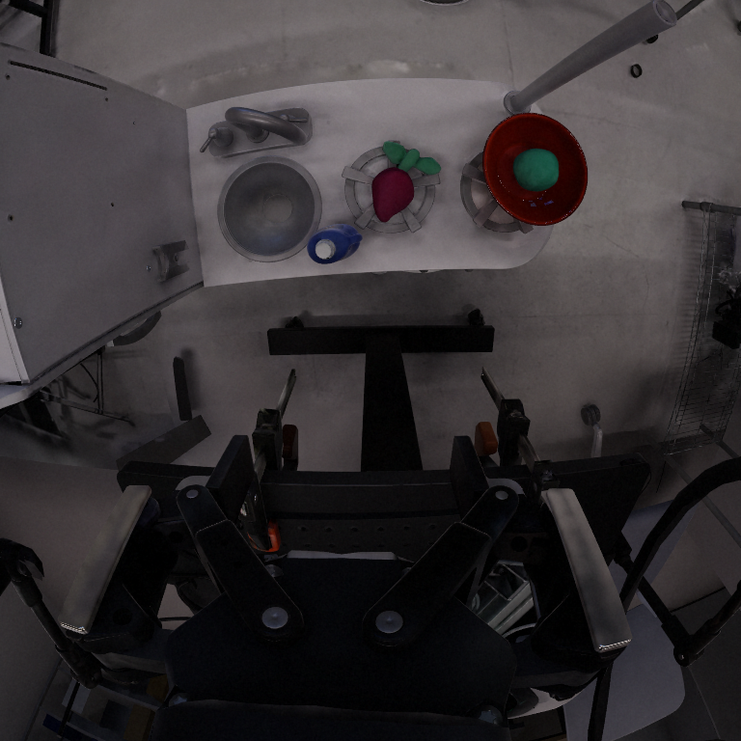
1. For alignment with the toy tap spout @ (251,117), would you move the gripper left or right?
left
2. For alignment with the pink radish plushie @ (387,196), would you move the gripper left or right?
right
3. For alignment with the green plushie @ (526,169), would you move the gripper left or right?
right
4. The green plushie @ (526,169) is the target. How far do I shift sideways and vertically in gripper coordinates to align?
right 214 mm, up 177 mm
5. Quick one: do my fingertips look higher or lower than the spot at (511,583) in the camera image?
higher
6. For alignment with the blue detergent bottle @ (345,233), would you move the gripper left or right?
left
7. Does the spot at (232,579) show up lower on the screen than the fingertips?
yes
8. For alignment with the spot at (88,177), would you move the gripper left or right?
left
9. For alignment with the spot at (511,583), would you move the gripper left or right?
right
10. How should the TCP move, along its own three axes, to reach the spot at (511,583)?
right 166 mm, down 262 mm, forward 97 mm
